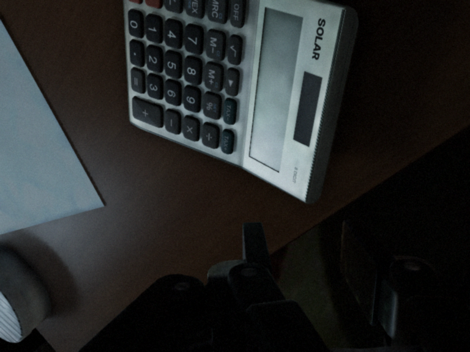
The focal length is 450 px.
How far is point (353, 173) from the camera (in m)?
0.243
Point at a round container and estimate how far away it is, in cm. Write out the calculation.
Location: (24, 282)
Opposite edges: (5, 246), (45, 319)
Apparent size = sqrt((45 - 5)^2 + (319 - 246)^2) = 83 px
Actual size: about 9.4 cm
Distance from the camera = focal length * actual size / apparent size = 450 * 9.4 / 83 = 51.0 cm
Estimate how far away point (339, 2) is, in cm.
20.9
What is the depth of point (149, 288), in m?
0.116
